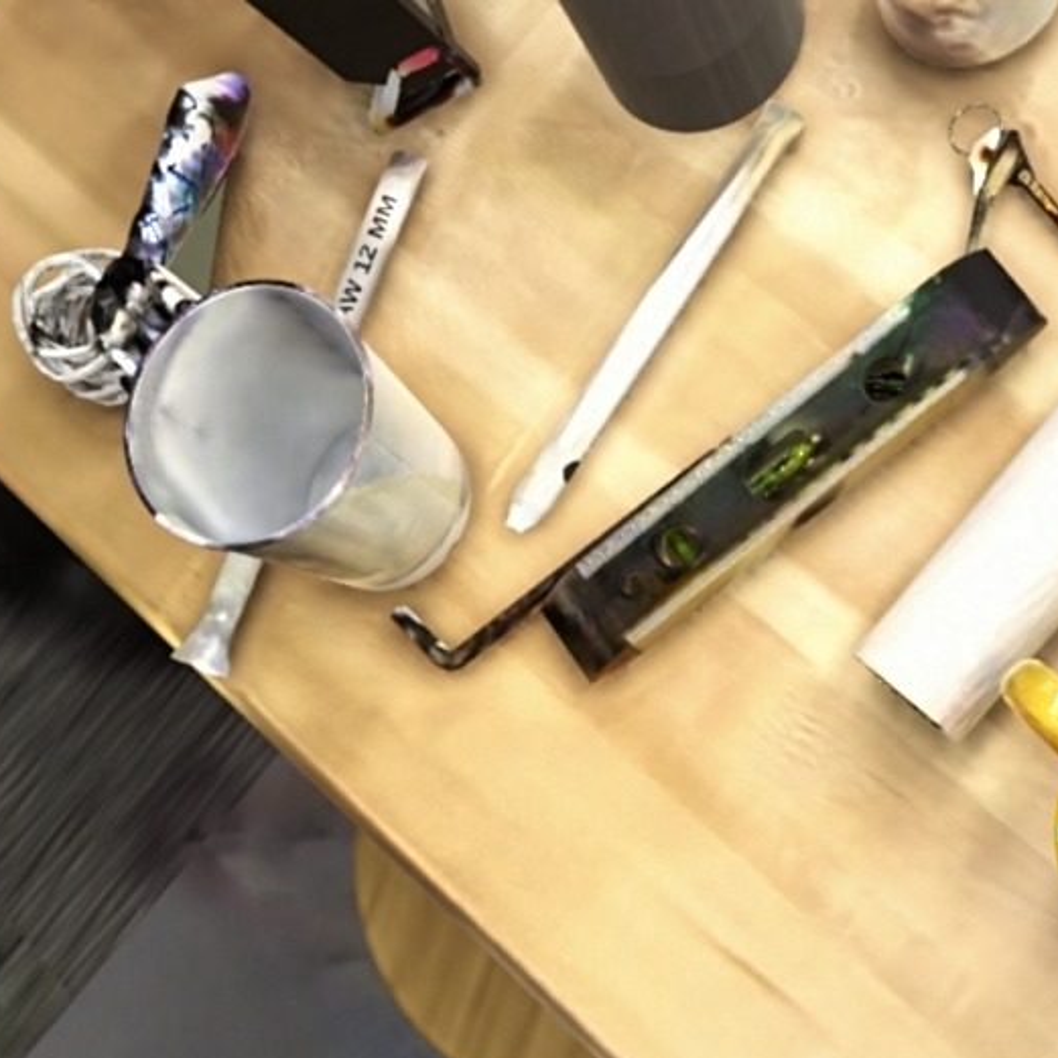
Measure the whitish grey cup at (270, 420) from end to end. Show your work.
True size ≈ 13.6 cm
Edge pixels: (132, 385), (466, 471)
Apparent size = √((466 - 132)² + (471 - 385)²) = 345 px
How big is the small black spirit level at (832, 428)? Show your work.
True size ≈ 22.9 cm
Edge pixels: (564, 643), (1016, 282)
Apparent size = √((1016 - 564)² + (643 - 282)²) = 578 px
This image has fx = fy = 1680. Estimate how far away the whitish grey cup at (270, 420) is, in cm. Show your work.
Depth = focal length · true size / apparent size = 1680 · 13.6 / 345 = 66.2 cm
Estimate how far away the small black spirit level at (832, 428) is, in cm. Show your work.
Depth = focal length · true size / apparent size = 1680 · 22.9 / 578 = 66.6 cm
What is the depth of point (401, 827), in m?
0.71
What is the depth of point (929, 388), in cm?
65.4
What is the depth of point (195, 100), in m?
0.74
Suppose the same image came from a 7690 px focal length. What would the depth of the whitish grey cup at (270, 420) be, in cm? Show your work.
Depth = focal length · true size / apparent size = 7690 · 13.6 / 345 = 303.1 cm
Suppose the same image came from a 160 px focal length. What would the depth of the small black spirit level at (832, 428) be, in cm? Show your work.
Depth = focal length · true size / apparent size = 160 · 22.9 / 578 = 6.3 cm
